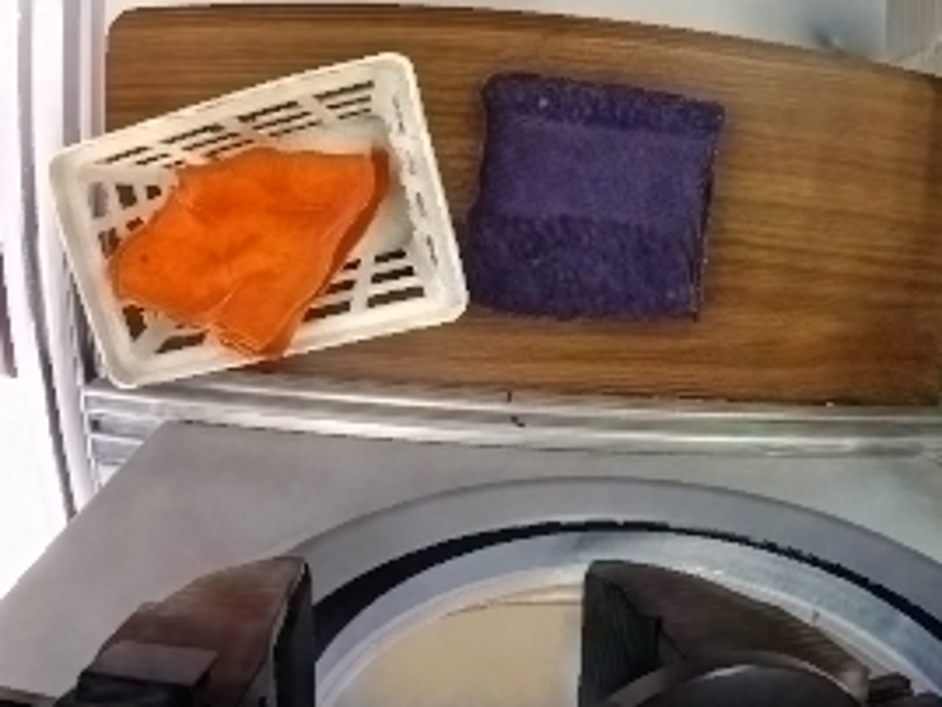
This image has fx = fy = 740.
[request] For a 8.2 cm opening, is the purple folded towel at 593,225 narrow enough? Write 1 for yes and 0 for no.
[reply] 0
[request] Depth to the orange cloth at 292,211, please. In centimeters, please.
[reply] 31.3
